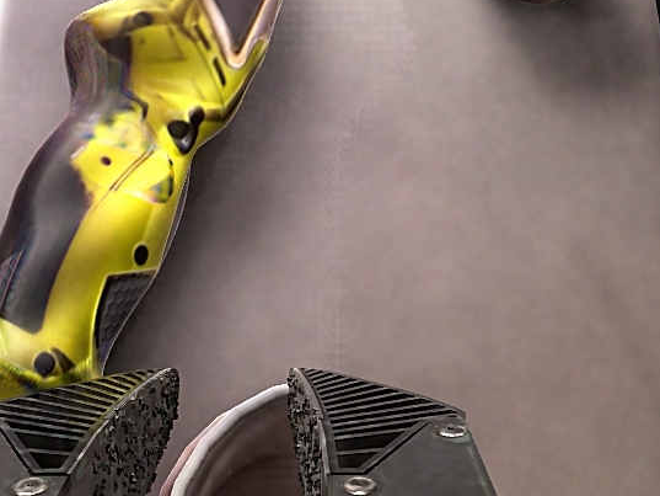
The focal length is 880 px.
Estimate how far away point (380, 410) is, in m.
0.155
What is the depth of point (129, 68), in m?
0.273
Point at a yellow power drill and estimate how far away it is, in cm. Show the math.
Pixel: (130, 90)
Edge pixels: (84, 11), (245, 91)
Size in pixels = √((245 − 84)² + (91 − 11)²) = 180 px
Actual size ≈ 5.8 cm
Depth = focal length × actual size / size in pixels = 880 × 5.8 / 180 = 28.4 cm
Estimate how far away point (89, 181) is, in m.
0.260
